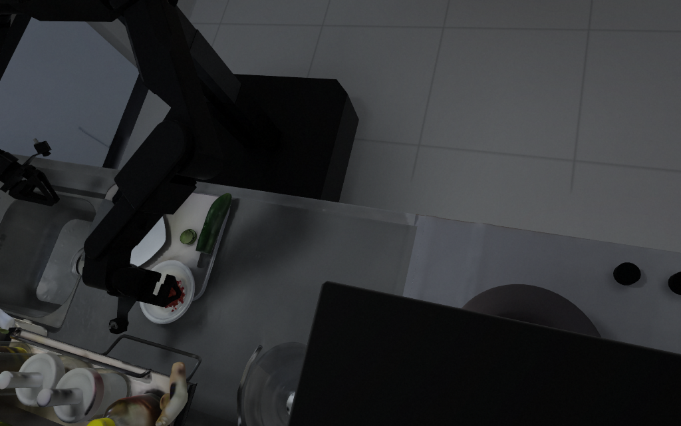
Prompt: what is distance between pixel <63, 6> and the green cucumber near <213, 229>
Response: Looks like 55.9 cm.

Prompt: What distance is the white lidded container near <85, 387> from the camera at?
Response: 69.0 cm, roughly.

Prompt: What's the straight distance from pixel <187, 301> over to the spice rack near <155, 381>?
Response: It's about 32.2 cm.

